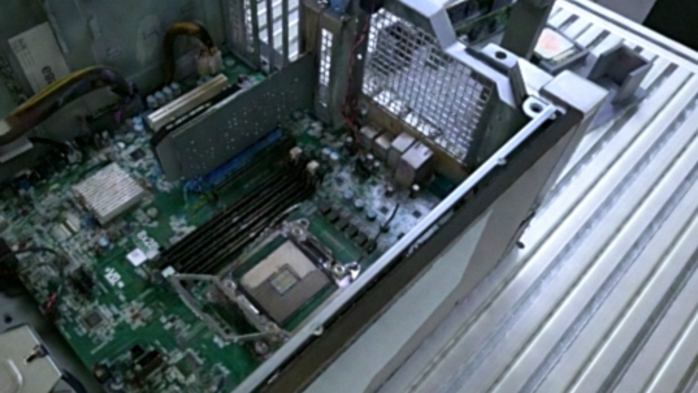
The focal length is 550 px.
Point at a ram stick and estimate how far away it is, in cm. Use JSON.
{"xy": [480, 4], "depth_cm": 61.7}
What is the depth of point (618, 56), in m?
0.558
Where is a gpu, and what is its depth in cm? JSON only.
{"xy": [220, 125], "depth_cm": 43.3}
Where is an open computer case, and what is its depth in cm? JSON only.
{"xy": [81, 267], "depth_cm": 41.3}
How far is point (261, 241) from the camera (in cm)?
43.7
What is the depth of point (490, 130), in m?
0.383
